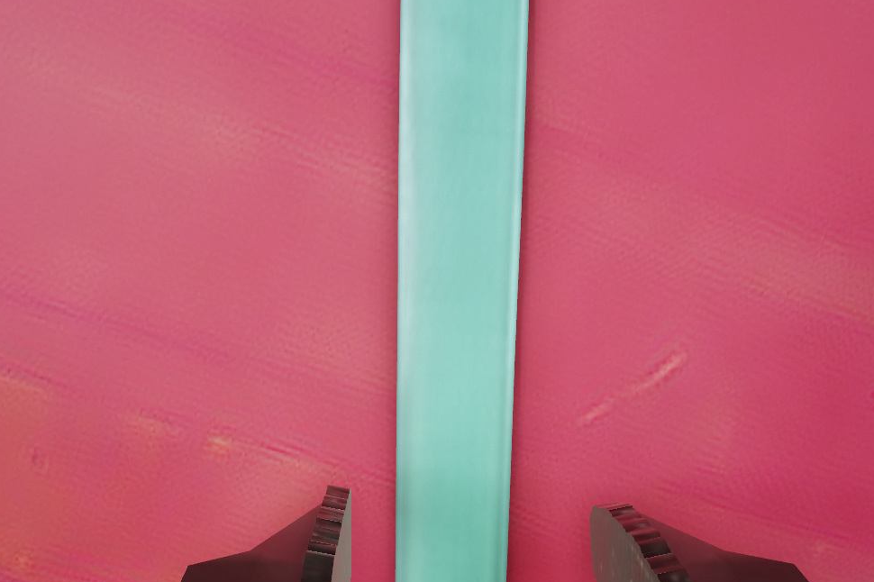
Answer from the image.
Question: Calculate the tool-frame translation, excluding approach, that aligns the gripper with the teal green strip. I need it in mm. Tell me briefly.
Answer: Slide 2 millimetres left and 31 millimetres up.

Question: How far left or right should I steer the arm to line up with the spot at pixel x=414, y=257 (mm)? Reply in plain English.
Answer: 7 millimetres left to line up with the spot at pixel x=414, y=257.

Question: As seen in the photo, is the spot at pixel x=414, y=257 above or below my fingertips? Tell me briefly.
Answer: In the photo, the spot at pixel x=414, y=257 is above the fingertips.

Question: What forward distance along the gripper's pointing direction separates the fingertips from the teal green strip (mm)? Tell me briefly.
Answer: It's 14 millimetres.

